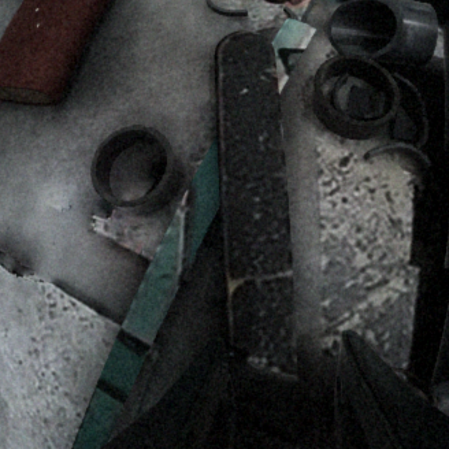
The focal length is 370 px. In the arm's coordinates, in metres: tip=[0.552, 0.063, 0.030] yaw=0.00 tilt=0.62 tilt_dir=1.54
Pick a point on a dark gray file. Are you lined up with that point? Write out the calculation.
Dark gray file: pixel (248, 184)
Going straight down, the gripper lands at: (280, 351)
Error right in the picture ≈ -0.006 m
Error up in the picture ≈ 0.048 m
Picture right, in the arm's axes = (cos(yaw), sin(yaw)) = (cos(0.00), sin(0.00)) = (1.000, 0.000)
Picture up, in the arm's axes = (-sin(yaw), cos(yaw)) = (0.000, 1.000)
Move = error right * picture right + error up * picture up = -0.006 * (1.000, 0.000) + 0.048 * (0.000, 1.000) = (-0.006, 0.048) m
New position = tip + move = (0.552, 0.063) + (-0.006, 0.048) = (0.546, 0.111) m
Distance to move = sqrt((-0.006)^2 + 0.048^2) = 0.048 m
Lined up (within 0.02 m)? 0.048 >= 0.02, so no
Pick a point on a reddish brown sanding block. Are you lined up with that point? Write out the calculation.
Reddish brown sanding block: pixel (39, 29)
Going straight down, the gripper lands at: (280, 351)
Error right in the picture ≈ -0.079 m
Error up in the picture ≈ 0.116 m
Picture right, in the arm's axes = (cos(yaw), sin(yaw)) = (cos(0.00), sin(0.00)) = (1.000, 0.000)
Picture up, in the arm's axes = (-sin(yaw), cos(yaw)) = (0.000, 1.000)
Move = error right * picture right + error up * picture up = -0.079 * (1.000, 0.000) + 0.116 * (0.000, 1.000) = (-0.079, 0.116) m
New position = tip + move = (0.552, 0.063) + (-0.079, 0.116) = (0.473, 0.179) m
Distance to move = sqrt((-0.079)^2 + 0.116^2) = 0.140 m
Lined up (within 0.02 m)? 0.140 >= 0.02, so no
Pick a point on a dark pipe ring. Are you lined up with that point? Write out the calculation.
Dark pipe ring: pixel (110, 144)
Going straight down, the gripper lands at: (280, 351)
Error right in the picture ≈ -0.049 m
Error up in the picture ≈ 0.066 m
Picture right, in the arm's axes = (cos(yaw), sin(yaw)) = (cos(0.00), sin(0.00)) = (1.000, 0.000)
Picture up, in the arm's axes = (-sin(yaw), cos(yaw)) = (0.000, 1.000)
Move = error right * picture right + error up * picture up = -0.049 * (1.000, 0.000) + 0.066 * (0.000, 1.000) = (-0.049, 0.066) m
New position = tip + move = (0.552, 0.063) + (-0.049, 0.066) = (0.503, 0.129) m
Distance to move = sqrt((-0.049)^2 + 0.066^2) = 0.082 m
Lined up (within 0.02 m)? 0.082 >= 0.02, so no
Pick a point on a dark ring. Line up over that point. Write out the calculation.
Dark ring: pixel (336, 65)
Going straight down, the gripper lands at: (280, 351)
Error right in the picture ≈ 0.025 m
Error up in the picture ≈ 0.088 m
Picture right, in the arm's axes = (cos(yaw), sin(yaw)) = (cos(0.00), sin(0.00)) = (1.000, 0.000)
Picture up, in the arm's axes = (-sin(yaw), cos(yaw)) = (0.000, 1.000)
Move = error right * picture right + error up * picture up = 0.025 * (1.000, 0.000) + 0.088 * (0.000, 1.000) = (0.025, 0.088) m
New position = tip + move = (0.552, 0.063) + (0.025, 0.088) = (0.577, 0.151) m
Distance to move = sqrt(0.025^2 + 0.088^2) = 0.091 m
Lined up before the move (within 0.02 m)? 0.091 >= 0.02, so no
